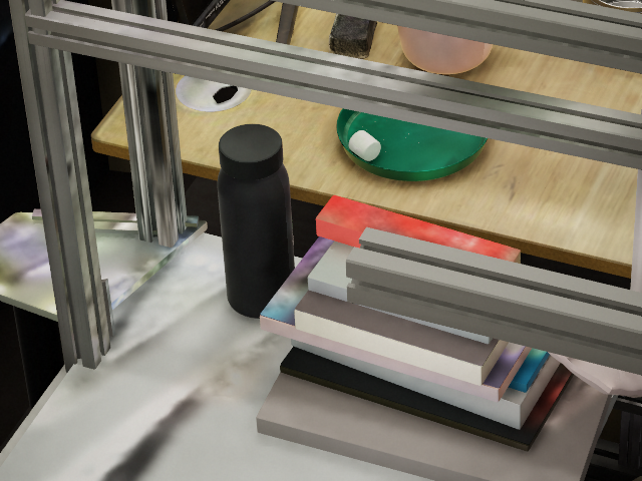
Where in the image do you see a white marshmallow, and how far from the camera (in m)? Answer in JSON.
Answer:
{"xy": [361, 141], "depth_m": 2.729}

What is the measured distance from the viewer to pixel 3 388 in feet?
11.708

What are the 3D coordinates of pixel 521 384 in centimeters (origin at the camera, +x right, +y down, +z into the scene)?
(20.9, 15.0, 240.1)

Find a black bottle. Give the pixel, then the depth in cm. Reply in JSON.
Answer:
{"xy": [259, 201], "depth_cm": 250.1}

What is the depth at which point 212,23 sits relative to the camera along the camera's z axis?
298.0cm

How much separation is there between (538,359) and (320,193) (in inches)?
15.93

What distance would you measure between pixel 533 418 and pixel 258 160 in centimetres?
40.3

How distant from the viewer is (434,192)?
106.07 inches

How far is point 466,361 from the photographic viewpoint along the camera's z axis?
7.747 ft

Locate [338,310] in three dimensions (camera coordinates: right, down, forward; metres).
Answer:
(0.019, 0.074, 2.430)

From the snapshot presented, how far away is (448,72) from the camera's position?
285.6cm

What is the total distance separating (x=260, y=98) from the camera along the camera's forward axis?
9.352 ft

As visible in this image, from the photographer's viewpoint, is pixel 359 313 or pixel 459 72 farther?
pixel 459 72

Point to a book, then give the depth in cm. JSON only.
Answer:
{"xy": [289, 296], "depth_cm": 249.0}

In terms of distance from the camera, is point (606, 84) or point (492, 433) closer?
point (492, 433)

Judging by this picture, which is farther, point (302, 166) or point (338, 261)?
point (302, 166)

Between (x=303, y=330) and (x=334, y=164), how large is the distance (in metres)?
0.353

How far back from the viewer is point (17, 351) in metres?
3.633

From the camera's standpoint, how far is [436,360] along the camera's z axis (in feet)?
7.801

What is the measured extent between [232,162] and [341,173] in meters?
0.278
